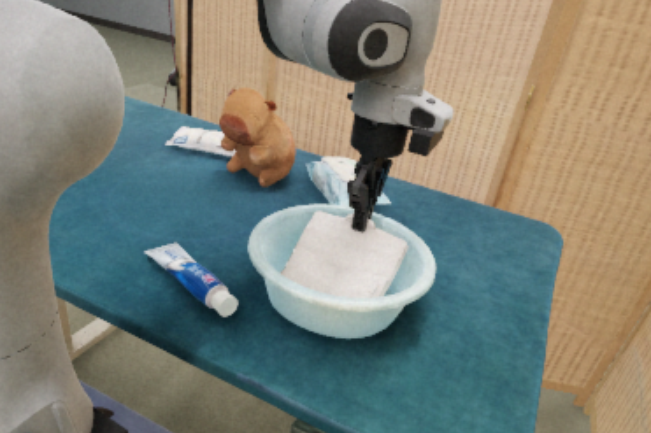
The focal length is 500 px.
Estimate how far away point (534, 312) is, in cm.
78.0
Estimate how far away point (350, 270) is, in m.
0.73
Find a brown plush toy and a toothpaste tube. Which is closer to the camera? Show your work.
Brown plush toy: pixel (267, 141), depth ≈ 98.7 cm
Toothpaste tube: pixel (176, 260), depth ≈ 74.1 cm
Compare the depths: 74.1 < 98.7
Closer to the camera: toothpaste tube
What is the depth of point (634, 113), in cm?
117.6
